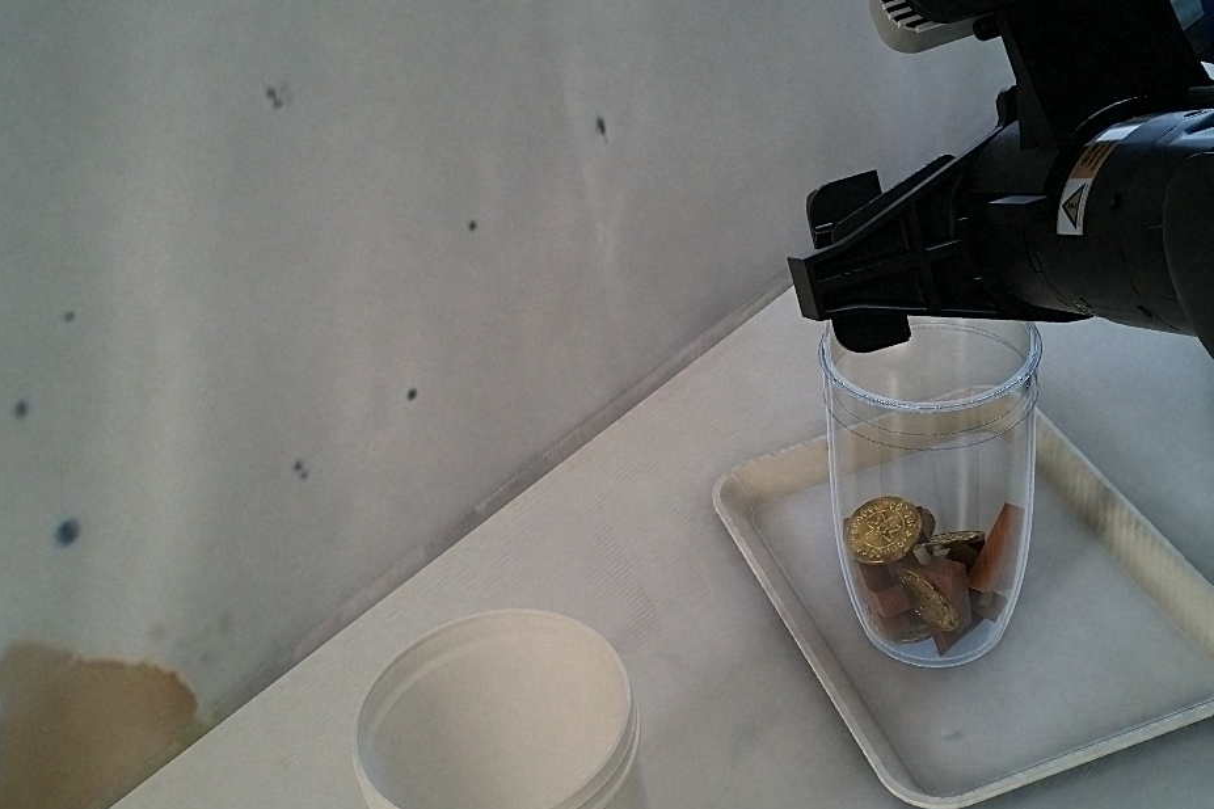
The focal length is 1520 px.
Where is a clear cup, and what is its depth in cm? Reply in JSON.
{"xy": [920, 509], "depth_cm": 61.1}
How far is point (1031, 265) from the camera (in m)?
0.430
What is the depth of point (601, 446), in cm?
85.4
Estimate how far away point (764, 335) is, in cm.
90.9
